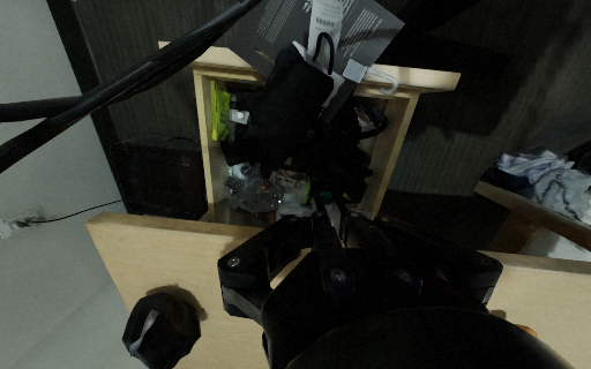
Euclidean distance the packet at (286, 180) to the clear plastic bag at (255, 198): 78 mm
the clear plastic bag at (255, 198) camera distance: 386 mm
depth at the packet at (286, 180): 402 mm
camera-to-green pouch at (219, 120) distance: 313 mm
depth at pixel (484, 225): 1037 mm
